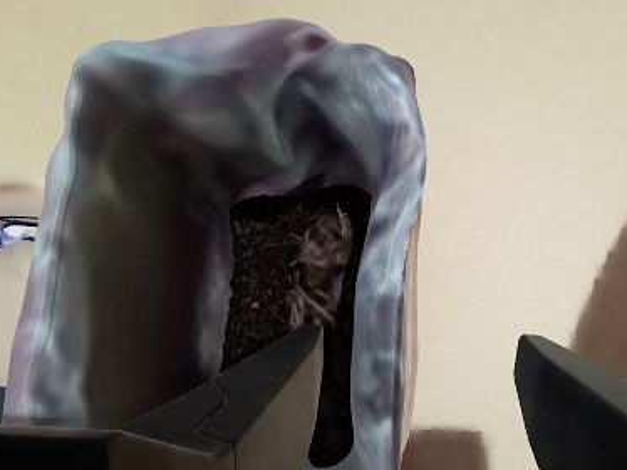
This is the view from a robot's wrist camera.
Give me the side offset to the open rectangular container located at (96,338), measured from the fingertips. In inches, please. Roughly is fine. 3 in to the left.
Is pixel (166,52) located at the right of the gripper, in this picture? No.
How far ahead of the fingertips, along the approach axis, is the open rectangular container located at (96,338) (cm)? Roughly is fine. 3 cm.
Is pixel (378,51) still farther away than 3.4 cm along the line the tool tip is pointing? Yes.
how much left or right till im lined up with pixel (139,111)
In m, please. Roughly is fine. 0.08 m to the left.
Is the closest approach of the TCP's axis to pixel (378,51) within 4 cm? No.
